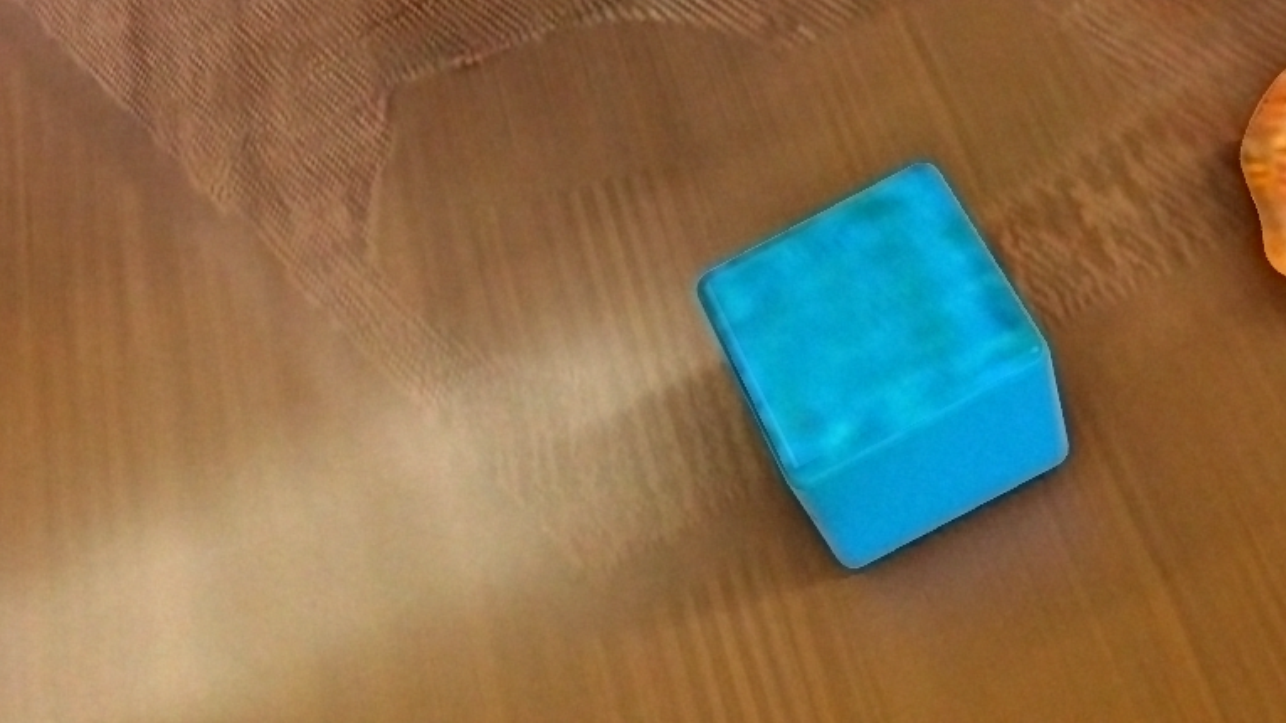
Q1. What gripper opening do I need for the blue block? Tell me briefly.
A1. About 0.030m across.

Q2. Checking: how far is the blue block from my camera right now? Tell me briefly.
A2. 0.162m from the camera.

